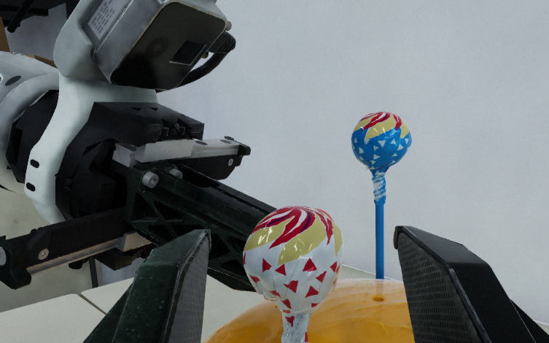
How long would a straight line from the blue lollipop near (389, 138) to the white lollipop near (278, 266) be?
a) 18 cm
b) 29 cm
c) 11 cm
c)
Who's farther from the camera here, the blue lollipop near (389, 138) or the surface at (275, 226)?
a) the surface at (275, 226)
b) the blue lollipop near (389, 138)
b)
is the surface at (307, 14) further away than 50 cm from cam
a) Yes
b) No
a)
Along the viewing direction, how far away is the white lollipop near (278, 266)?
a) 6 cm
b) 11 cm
b)
